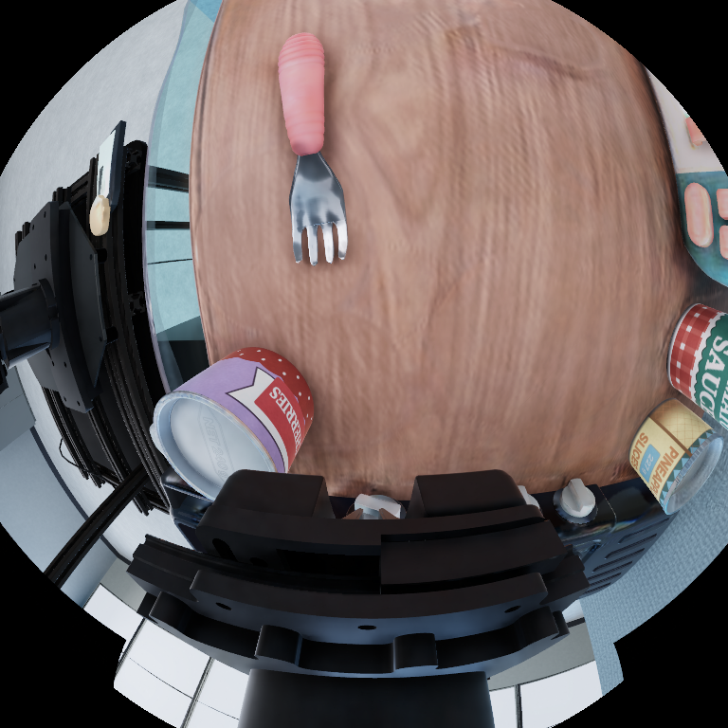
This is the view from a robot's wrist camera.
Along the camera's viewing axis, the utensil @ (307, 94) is 8.1 cm out.
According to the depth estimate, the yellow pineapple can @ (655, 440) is 11.3 cm from the camera.
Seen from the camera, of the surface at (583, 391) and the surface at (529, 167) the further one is the surface at (583, 391).
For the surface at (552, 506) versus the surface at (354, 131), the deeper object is the surface at (552, 506).
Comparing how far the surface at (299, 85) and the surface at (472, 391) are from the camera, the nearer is the surface at (299, 85).
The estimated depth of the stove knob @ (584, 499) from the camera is 13.1 cm.
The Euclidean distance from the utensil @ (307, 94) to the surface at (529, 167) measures 10.5 cm.
